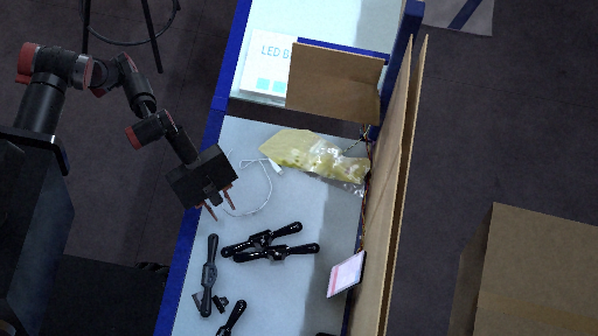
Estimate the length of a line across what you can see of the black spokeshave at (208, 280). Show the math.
True size ≈ 20.6 cm
Endpoints: (204, 317), (214, 233)
Apparent size = sqrt((214 - 204)^2 + (317 - 233)^2) = 85 px
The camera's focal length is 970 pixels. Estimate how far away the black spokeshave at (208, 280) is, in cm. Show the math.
Distance from the camera = focal length * true size / apparent size = 970 * 20.6 / 85 = 235.1 cm
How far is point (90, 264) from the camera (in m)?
2.737
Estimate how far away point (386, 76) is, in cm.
220.3
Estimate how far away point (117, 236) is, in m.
3.100
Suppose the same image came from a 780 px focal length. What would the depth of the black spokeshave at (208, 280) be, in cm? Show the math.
Distance from the camera = focal length * true size / apparent size = 780 * 20.6 / 85 = 189.0 cm
